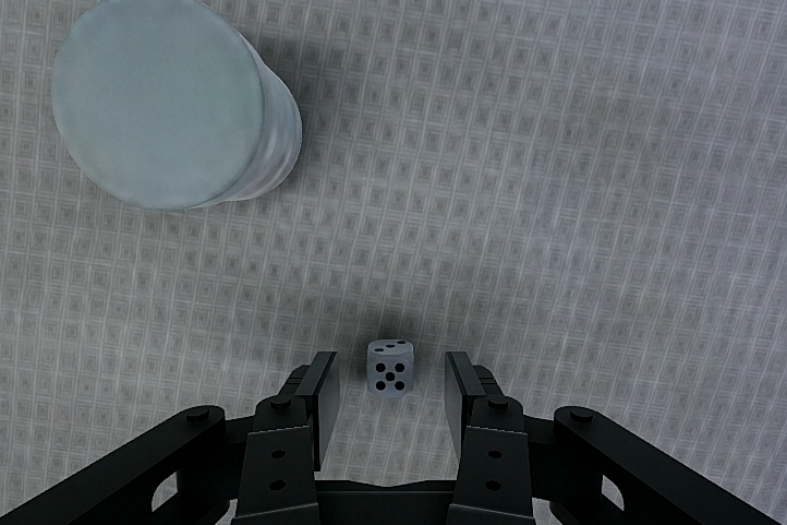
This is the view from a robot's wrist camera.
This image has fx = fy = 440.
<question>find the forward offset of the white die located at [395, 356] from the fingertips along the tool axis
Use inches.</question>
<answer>Approx. 0.2 in</answer>
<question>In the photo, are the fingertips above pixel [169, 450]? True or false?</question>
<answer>True</answer>
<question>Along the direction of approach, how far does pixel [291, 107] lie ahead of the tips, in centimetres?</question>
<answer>Approx. 0.6 cm</answer>
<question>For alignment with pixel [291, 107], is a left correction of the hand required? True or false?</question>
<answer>True</answer>
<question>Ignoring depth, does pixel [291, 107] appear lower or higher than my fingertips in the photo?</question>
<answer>Higher</answer>
